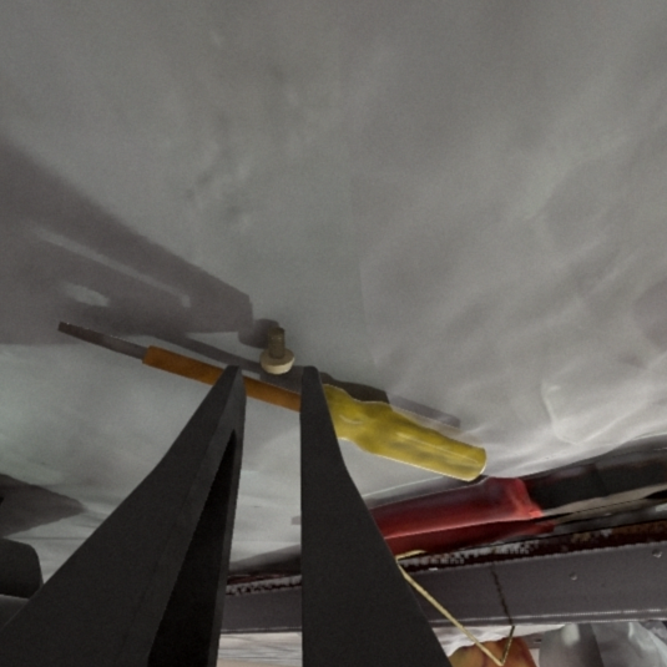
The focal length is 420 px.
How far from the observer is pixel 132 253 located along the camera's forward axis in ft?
0.32

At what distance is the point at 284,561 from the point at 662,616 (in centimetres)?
23.5

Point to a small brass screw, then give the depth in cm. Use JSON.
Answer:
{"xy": [277, 354], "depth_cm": 12.0}

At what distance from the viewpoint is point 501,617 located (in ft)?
0.94

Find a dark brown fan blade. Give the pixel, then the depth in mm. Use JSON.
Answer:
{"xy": [481, 582], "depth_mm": 267}

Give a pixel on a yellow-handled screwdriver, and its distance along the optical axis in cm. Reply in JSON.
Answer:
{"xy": [415, 439], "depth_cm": 14.3}

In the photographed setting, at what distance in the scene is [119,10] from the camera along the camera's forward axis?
62mm

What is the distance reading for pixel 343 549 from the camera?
2.39 inches

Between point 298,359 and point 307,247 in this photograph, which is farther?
point 298,359

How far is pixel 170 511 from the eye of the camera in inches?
2.57

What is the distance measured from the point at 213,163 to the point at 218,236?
1.8cm

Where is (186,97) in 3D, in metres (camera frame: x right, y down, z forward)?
(-0.027, -0.043, 0.072)

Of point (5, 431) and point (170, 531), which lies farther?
point (5, 431)

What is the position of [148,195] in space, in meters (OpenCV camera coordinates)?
(-0.040, -0.030, 0.087)

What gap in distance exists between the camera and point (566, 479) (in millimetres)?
191

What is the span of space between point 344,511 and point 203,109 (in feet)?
0.24

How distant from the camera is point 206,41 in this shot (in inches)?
2.58

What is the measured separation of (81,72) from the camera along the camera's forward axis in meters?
0.07

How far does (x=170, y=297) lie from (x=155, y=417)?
0.07m

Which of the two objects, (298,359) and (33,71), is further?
(298,359)
